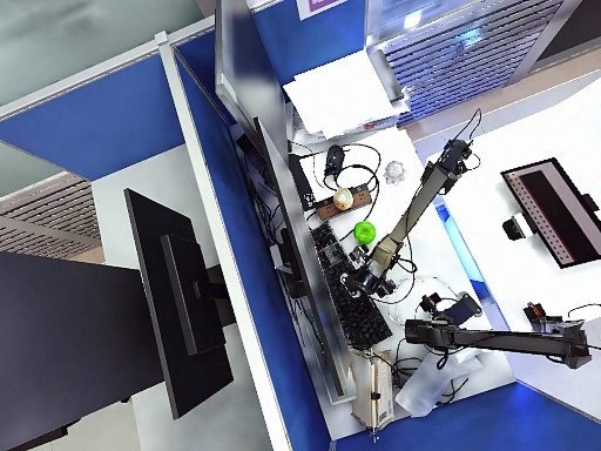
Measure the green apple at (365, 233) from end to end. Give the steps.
Actual size ≈ 7.9 cm
Opposite edges: (356, 224), (373, 241)
Size in pixels = √((373 − 356)² + (241 − 224)²) = 24 px
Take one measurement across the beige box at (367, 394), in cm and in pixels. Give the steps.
Actual size ≈ 10.9 cm
Opposite edges: (355, 395), (391, 394)
Size in pixels = √((391 − 355)² + (395 − 394)²) = 36 px
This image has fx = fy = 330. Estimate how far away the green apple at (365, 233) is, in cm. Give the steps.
Distance = focal length × actual size / size in pixels = 330 × 7.9 / 24 = 108.6 cm
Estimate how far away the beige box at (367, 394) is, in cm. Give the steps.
Distance = focal length × actual size / size in pixels = 330 × 10.9 / 36 = 99.9 cm
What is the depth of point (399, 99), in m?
1.17
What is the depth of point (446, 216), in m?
1.73
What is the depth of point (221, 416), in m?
1.11
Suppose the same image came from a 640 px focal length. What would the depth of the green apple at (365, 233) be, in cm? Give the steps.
Distance = focal length × actual size / size in pixels = 640 × 7.9 / 24 = 210.7 cm
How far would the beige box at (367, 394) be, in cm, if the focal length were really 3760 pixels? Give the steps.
Distance = focal length × actual size / size in pixels = 3760 × 10.9 / 36 = 1138.4 cm
